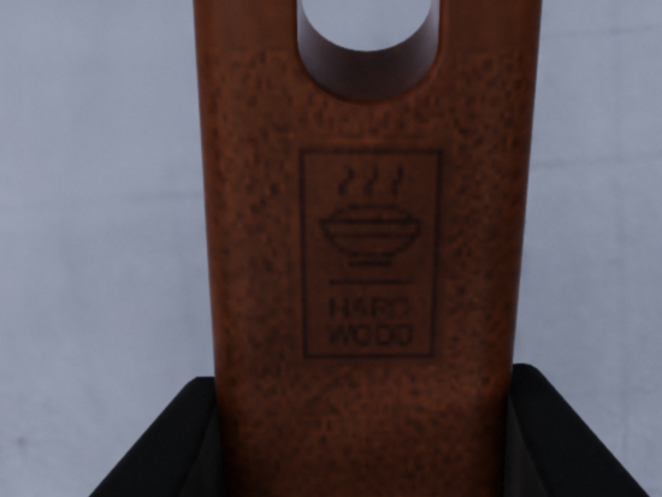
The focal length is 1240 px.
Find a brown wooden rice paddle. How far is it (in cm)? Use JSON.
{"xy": [320, 247], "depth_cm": 9.6}
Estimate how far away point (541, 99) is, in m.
0.213
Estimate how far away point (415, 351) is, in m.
0.101
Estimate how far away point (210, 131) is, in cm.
9.1
